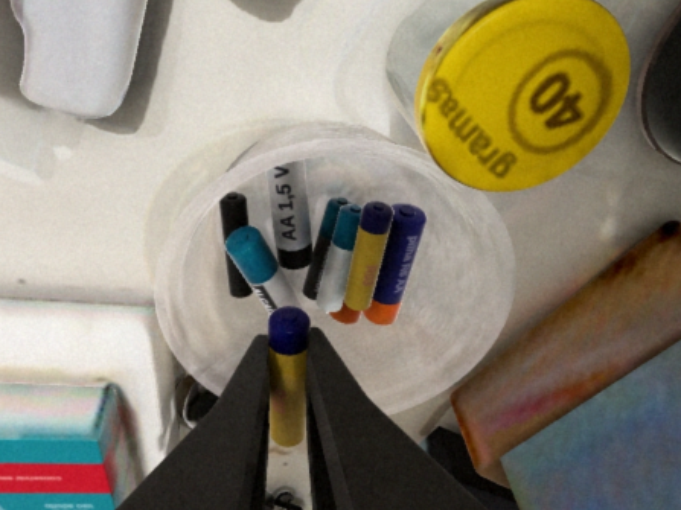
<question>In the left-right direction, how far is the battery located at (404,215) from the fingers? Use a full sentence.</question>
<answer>Taken left-right from the claw, the battery located at (404,215) is located 0.037 m to the right.</answer>
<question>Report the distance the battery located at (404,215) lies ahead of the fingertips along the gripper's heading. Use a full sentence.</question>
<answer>The along-axis distance from the fingertips to the battery located at (404,215) works out to 0.048 m.</answer>
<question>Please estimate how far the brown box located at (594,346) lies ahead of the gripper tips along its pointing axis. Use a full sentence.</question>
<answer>Along the gripper's pointing direction, the brown box located at (594,346) lies ahead of the fingertips by 0.043 m.</answer>
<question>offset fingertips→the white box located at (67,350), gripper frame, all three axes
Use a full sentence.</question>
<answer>Expressed in the hand's own frame, the displacement to the white box located at (67,350) is 0.079 m to the left, 0.041 m down and 0.041 m forward.</answer>
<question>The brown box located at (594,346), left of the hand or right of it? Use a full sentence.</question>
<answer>For alignment with the brown box located at (594,346), the direction of travel is right.</answer>
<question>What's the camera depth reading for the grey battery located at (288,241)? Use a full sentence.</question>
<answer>The camera sees the grey battery located at (288,241) at a depth of 0.161 m.</answer>
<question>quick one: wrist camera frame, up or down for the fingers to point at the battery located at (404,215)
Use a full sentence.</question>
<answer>To line up on the battery located at (404,215), the camera view shows the gripper should go up.</answer>
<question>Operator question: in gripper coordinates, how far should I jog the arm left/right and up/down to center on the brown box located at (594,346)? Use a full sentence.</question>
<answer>The sideways and vertical offset from the gripper's axis to the brown box located at (594,346) is 0.113 m to the right and 0.040 m down.</answer>
